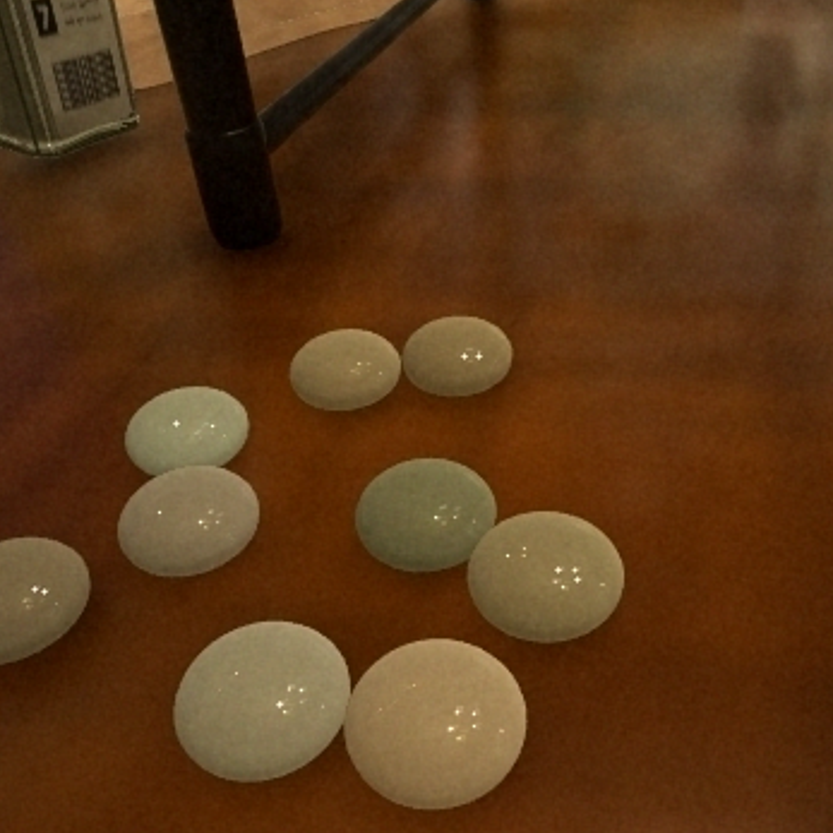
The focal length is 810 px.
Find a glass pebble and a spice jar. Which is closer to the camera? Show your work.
Glass pebble: at (570, 570), depth ≈ 9.1 cm
Spice jar: at (39, 61), depth ≈ 22.8 cm
Depths: 9.1 < 22.8
Closer to the camera: glass pebble
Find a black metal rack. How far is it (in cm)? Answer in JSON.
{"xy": [231, 186], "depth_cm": 17.5}
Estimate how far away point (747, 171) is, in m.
0.202
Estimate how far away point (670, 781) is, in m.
0.081
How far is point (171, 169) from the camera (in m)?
0.236
